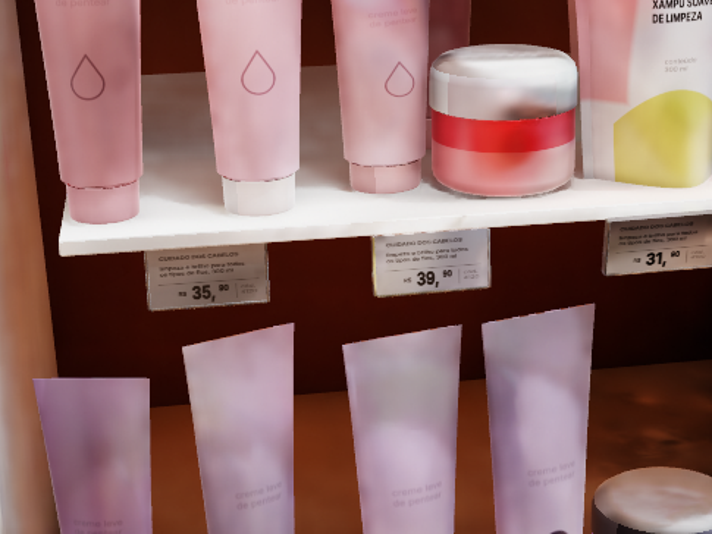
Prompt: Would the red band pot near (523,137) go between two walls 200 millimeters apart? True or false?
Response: true

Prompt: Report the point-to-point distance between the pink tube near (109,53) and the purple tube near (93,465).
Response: 237 millimeters

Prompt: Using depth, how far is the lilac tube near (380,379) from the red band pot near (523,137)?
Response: 158 millimeters

